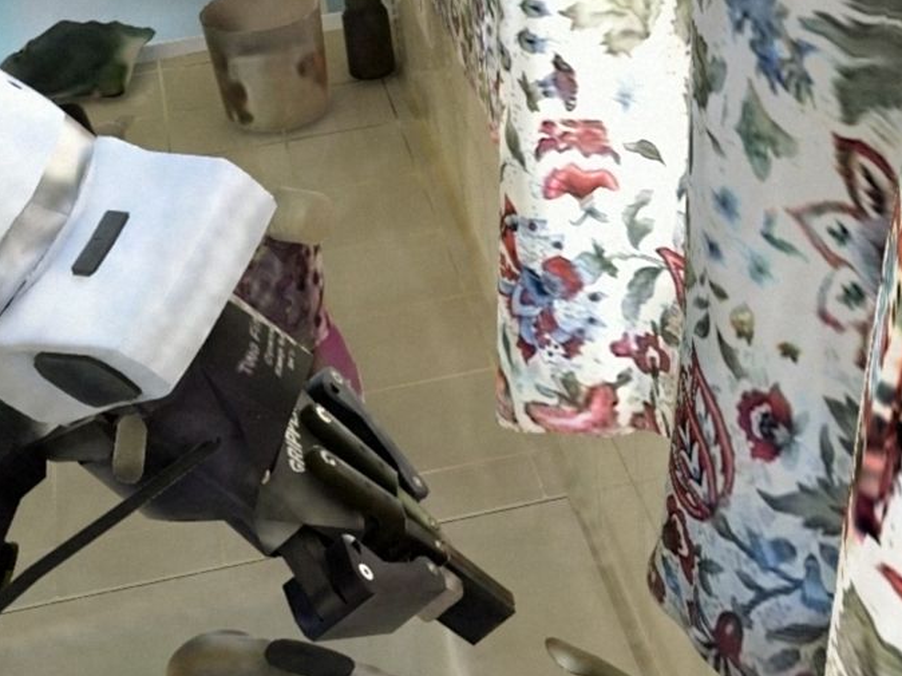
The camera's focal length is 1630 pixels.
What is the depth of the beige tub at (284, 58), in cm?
154.4
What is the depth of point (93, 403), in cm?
43.7
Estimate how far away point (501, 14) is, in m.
0.561
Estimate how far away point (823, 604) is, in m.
0.489
